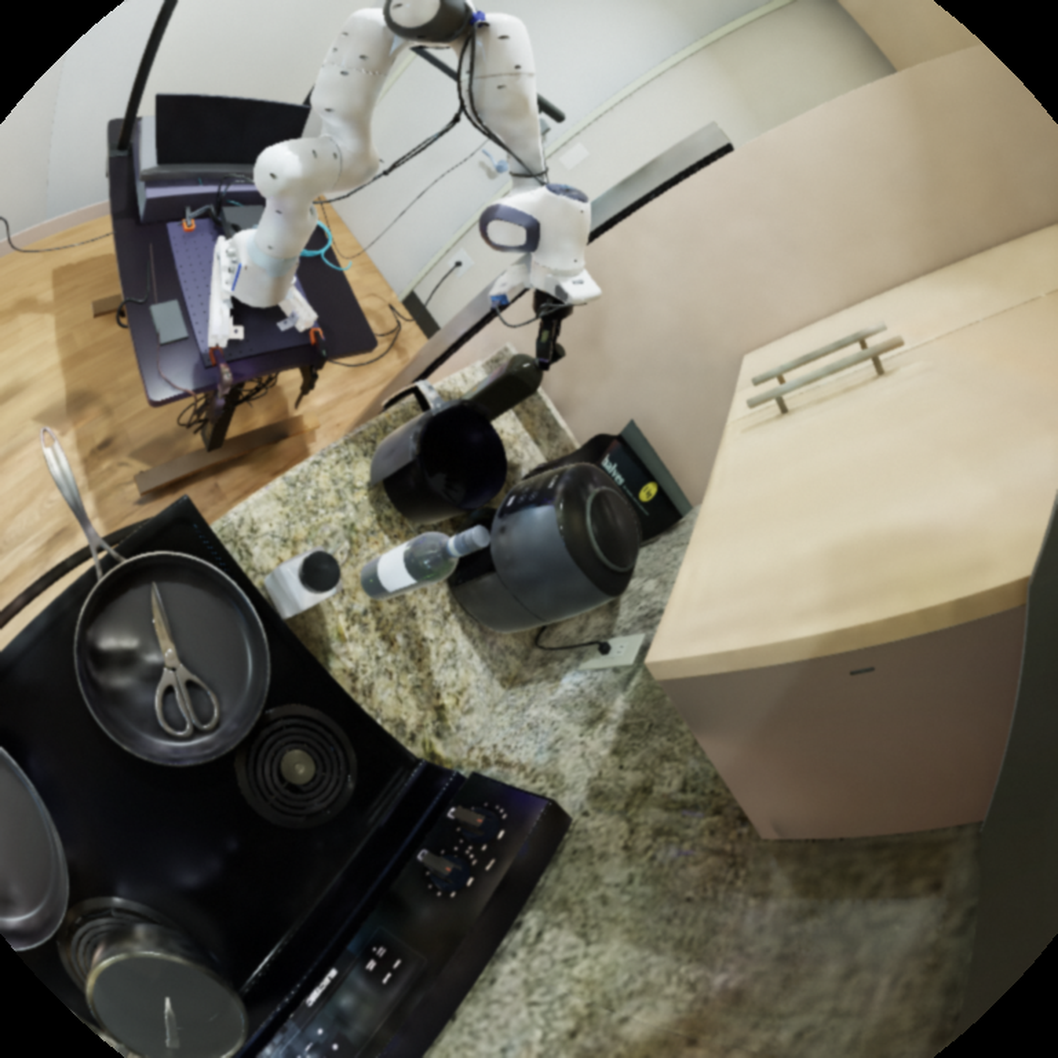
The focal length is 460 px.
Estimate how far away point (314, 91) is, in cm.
41.6
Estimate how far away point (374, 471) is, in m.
0.79
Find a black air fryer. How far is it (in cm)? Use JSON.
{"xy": [522, 577], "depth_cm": 74.8}
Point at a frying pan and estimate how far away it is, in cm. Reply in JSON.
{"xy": [226, 657], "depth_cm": 51.8}
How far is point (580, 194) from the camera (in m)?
0.57
